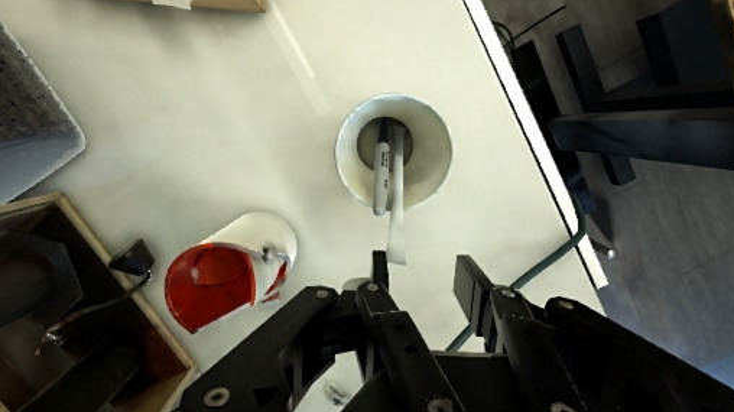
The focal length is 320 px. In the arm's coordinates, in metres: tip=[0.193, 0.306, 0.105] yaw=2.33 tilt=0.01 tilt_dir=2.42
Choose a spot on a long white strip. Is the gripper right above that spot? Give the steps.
Long white strip: at (399, 256)
Going straight down, the gripper lands at: (389, 193)
Offset right in the image: about -0.005 m, ignoring height (the point only appears right of the landing spot because of the viewpoint)
Offset up in the image: about -0.008 m
Image right, in the arm's axes = (cos(yaw), sin(yaw)) = (cos(2.33), sin(2.33)) = (-0.688, 0.725)
Image up, in the arm's axes = (-sin(yaw), cos(yaw)) = (-0.725, -0.688)
Move = offset right * image right + offset up * image up = -0.005 * (-0.688, 0.725) + (-0.008) * (-0.725, -0.688) = (0.009, 0.002) m
New position = tip + move = (0.193, 0.306) + (0.009, 0.002) = (0.202, 0.308) m
Length of the move = sqrt(0.009^2 + 0.002^2) = 0.009 m
Lined up (within 0.02 m)? 0.009 < 0.02, so yes
